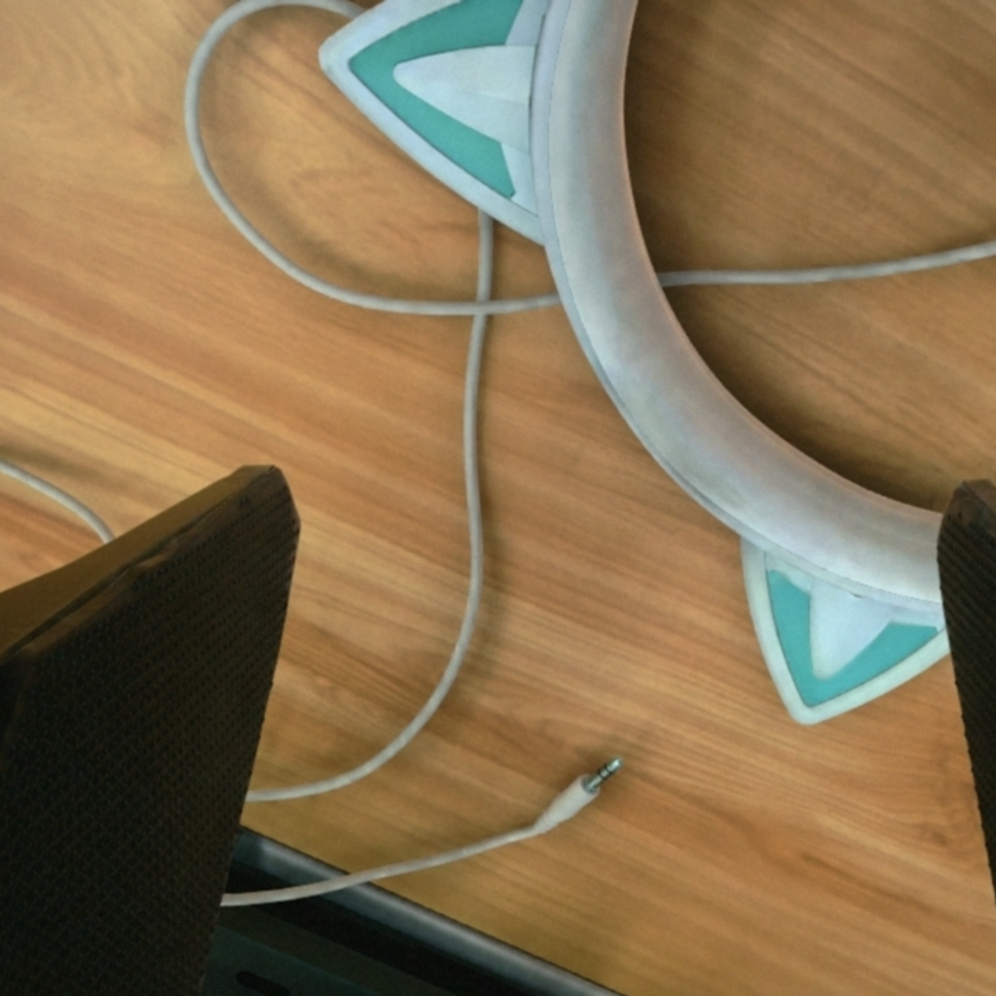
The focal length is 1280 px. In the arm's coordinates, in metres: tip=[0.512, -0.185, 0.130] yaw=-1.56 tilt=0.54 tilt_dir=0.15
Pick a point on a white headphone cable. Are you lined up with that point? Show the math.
White headphone cable: at (486, 253)
Spot straight below the gripper: (700, 180)
Offset right in the image ≈ -0.045 m
Offset up in the image ≈ -0.017 m
Image right, in the arm's axes = (cos(yaw), sin(yaw)) = (cos(-1.56), sin(-1.56)) = (0.011, -1.000)
Image up, in the arm's axes = (-sin(yaw), cos(yaw)) = (1.000, 0.011)
Move = offset right × image right + offset up × image up = -0.045 × (0.011, -1.000) + (-0.017) × (1.000, 0.011) = (-0.017, 0.045) m
Target = tip + move = (0.512, -0.185) + (-0.017, 0.045) = (0.495, -0.140) m
Length of the move = √((-0.017)² + 0.045²) = 0.048 m
Lined up (within 0.02 m)? 0.048 ≥ 0.02, so no
